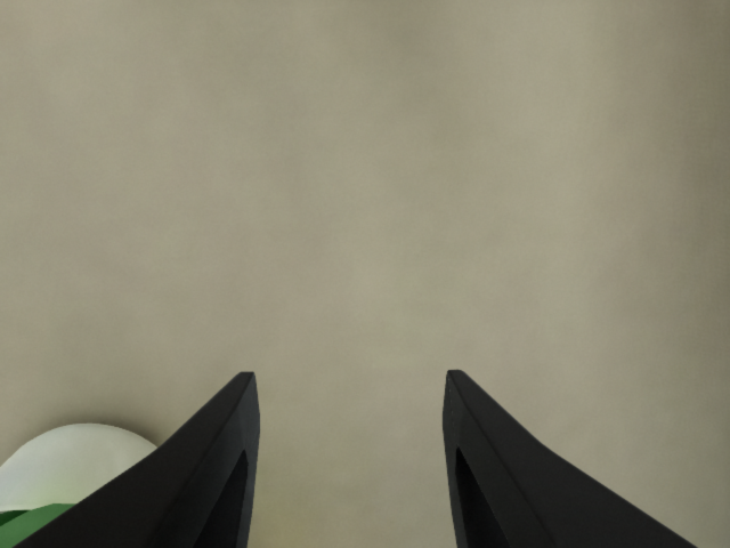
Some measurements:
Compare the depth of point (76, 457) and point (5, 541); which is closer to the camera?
Point (5, 541)
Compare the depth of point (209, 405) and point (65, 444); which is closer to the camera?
Point (209, 405)
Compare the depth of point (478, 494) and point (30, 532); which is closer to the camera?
Point (478, 494)
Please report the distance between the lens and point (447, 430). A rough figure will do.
11cm
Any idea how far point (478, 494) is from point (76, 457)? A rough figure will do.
27cm
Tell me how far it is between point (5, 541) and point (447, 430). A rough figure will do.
21cm
